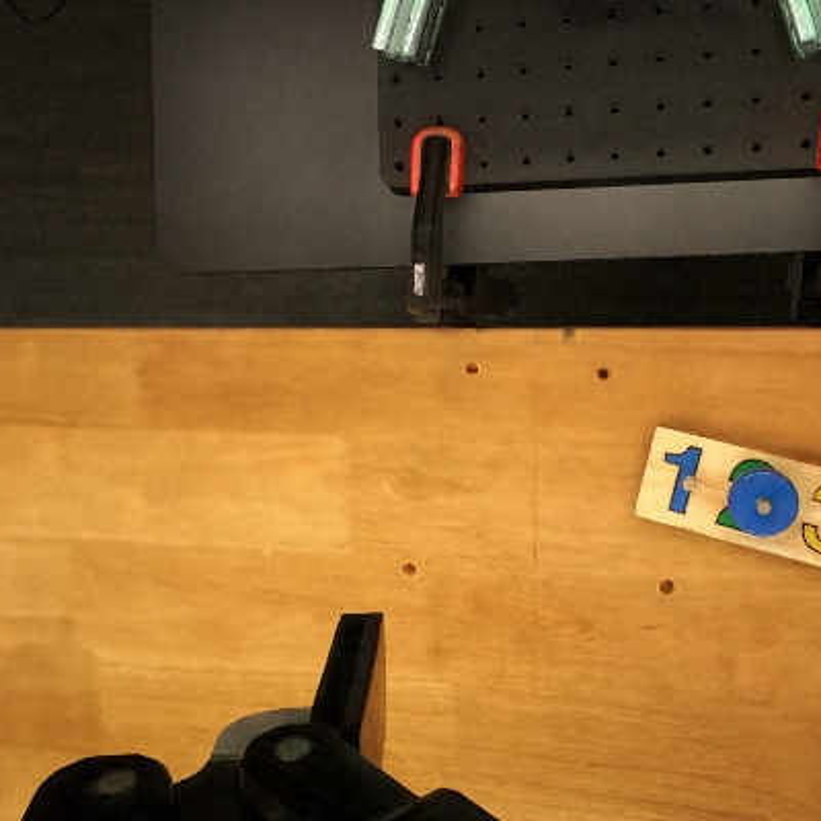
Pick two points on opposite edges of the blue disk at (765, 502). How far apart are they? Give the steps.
Real size ~ 3.8 cm
Edges: (726, 502), (798, 502)
Size in pixels = 798 - 726 = 72 px
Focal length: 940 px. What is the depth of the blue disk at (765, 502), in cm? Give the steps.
Depth = focal length * real size / size in pixels = 940 * 3.8 / 72 = 49.6 cm
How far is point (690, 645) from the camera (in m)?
0.557
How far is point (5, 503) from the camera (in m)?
0.659
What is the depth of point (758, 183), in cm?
52.7
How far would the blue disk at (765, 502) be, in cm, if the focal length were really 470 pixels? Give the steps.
Depth = focal length * real size / size in pixels = 470 * 3.8 / 72 = 24.8 cm
